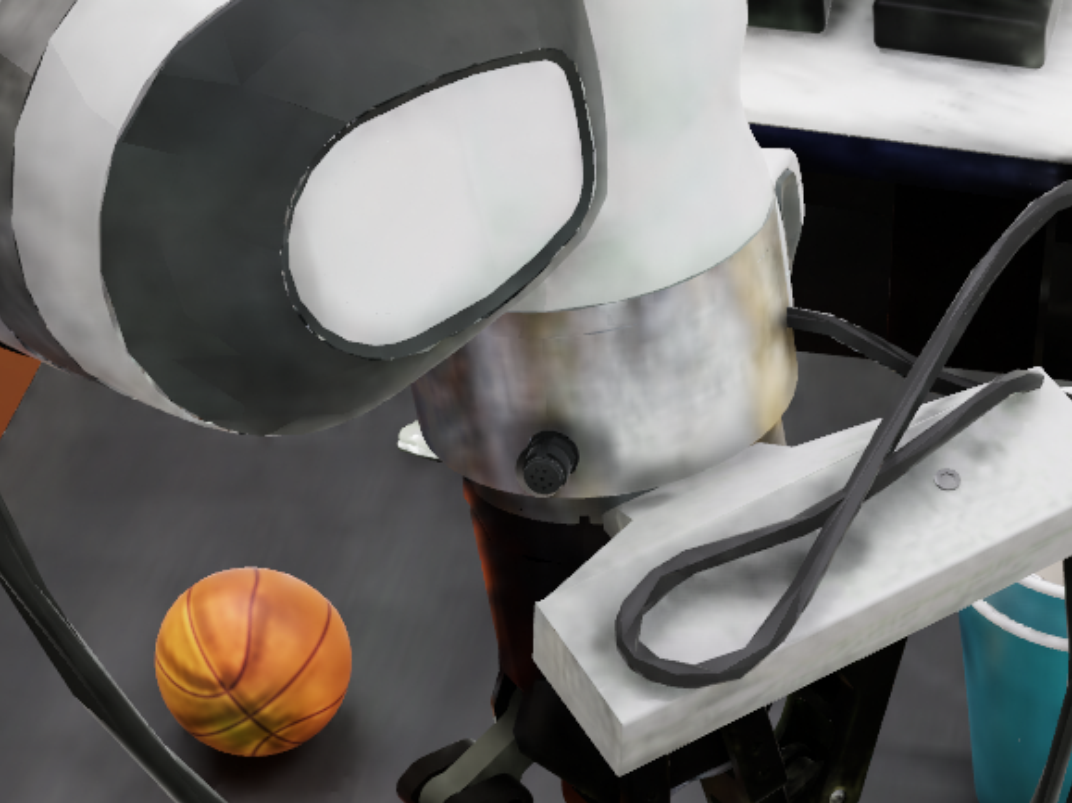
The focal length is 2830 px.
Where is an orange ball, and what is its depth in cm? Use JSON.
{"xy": [278, 692], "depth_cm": 92.6}
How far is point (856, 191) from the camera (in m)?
2.351
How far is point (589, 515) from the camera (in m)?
0.622
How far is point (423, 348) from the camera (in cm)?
52.3
